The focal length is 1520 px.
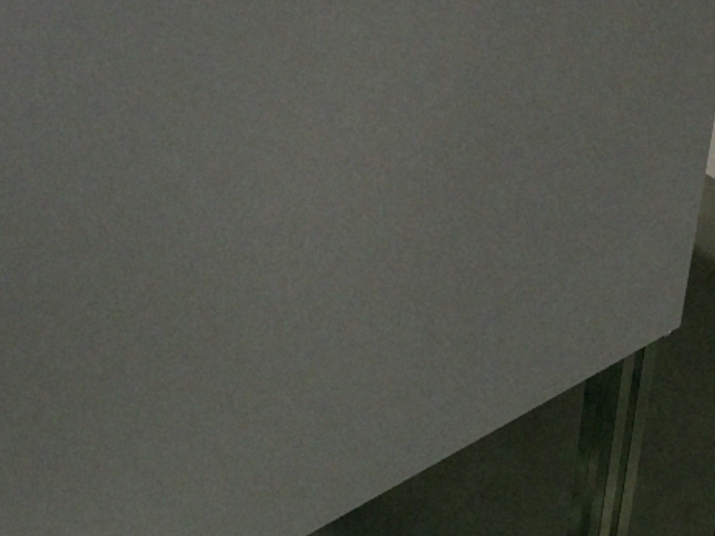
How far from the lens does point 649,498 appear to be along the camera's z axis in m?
1.749

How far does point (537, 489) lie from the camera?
5.779ft

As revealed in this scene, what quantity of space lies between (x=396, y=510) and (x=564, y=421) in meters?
0.253

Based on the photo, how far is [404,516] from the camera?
172.9cm

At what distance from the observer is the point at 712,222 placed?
7.107ft

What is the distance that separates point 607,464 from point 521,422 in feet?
2.849

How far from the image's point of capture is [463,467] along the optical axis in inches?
70.44

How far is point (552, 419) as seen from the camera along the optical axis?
1.852m

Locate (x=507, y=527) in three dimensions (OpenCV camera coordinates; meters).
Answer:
(0.170, 0.294, 1.715)

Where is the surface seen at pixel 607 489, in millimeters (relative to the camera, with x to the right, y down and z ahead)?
(165, 145, 997)

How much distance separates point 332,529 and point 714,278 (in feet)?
2.245

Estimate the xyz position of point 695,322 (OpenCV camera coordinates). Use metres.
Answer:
(0.444, 0.072, 1.994)

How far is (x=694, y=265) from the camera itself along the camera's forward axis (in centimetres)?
208.9

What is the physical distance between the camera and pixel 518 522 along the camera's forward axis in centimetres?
172.1

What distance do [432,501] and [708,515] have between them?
1.034 feet

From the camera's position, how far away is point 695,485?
1.764 metres
